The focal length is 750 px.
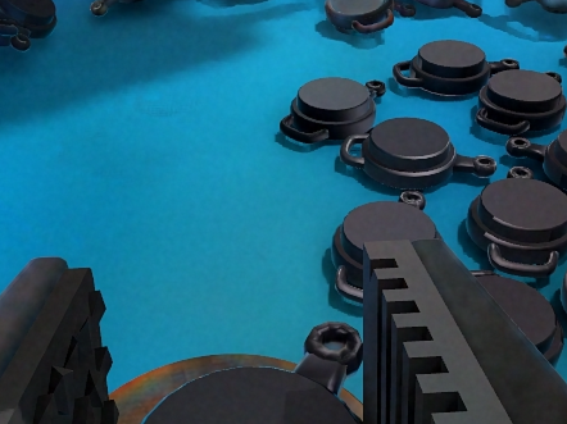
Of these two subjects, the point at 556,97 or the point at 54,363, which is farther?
the point at 556,97

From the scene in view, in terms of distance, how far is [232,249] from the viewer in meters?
0.175

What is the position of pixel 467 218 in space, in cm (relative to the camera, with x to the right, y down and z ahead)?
(4.3, 0.2, 17.7)

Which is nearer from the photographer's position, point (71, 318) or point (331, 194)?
point (71, 318)

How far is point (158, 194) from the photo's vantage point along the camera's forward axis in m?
0.194

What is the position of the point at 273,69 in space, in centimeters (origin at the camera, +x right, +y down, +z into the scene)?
(-0.3, -4.7, 25.0)

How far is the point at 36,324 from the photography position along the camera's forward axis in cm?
5.4

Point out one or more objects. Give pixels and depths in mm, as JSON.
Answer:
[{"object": "black round disc", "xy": [535, 100], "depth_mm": 210}]

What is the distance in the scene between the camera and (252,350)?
149mm

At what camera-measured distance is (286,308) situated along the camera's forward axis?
0.159 meters

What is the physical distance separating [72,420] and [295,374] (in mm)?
22

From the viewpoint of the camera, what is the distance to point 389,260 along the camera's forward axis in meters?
0.061

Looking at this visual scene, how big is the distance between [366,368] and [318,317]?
90 mm

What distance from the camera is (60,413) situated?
0.051m

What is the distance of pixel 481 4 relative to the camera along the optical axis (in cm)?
29.4

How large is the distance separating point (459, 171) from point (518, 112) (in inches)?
1.27

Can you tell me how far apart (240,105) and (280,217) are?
59mm

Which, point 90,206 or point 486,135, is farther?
point 486,135
